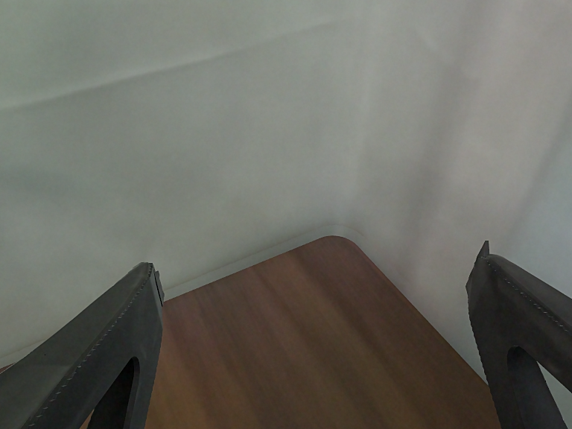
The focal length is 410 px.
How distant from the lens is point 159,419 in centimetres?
24.7

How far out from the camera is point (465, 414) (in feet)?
0.830

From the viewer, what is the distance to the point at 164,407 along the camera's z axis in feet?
0.828

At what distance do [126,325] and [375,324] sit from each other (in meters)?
0.250

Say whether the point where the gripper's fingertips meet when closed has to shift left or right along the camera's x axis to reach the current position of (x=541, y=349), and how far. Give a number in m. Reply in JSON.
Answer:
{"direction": "right", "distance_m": 0.035}

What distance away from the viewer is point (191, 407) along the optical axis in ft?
0.828

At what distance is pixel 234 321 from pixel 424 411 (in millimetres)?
137

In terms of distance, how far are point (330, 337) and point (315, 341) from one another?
1.1cm

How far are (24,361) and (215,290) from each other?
10.29 inches

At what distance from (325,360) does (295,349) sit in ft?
0.070

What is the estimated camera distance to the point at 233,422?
0.247 meters

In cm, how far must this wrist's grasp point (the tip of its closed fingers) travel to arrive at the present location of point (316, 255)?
24.9

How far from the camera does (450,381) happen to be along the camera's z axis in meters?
0.267

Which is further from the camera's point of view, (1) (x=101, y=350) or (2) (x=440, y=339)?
(2) (x=440, y=339)

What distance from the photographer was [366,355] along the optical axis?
27.9 cm

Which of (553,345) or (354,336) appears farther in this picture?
(354,336)

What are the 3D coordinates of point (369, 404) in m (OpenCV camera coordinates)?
(0.051, 0.117, 0.256)

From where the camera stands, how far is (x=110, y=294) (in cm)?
7.5

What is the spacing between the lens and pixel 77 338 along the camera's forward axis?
62mm

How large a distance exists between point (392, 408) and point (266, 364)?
0.083 metres

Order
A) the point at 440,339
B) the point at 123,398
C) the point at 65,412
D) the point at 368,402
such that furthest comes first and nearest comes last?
the point at 440,339
the point at 368,402
the point at 123,398
the point at 65,412

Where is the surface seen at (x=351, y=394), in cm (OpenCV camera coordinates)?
(4.1, 11.3, 26.0)

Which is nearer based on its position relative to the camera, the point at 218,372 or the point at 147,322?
the point at 147,322

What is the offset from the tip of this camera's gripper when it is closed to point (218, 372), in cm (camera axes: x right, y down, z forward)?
(-5.1, 8.8, 17.6)

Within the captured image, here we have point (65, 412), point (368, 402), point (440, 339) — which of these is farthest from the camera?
point (440, 339)

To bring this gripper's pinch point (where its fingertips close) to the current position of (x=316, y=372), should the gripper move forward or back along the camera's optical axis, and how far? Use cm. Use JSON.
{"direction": "forward", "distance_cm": 17.7}

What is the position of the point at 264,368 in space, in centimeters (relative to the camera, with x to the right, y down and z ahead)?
(-1.4, 10.1, 27.1)
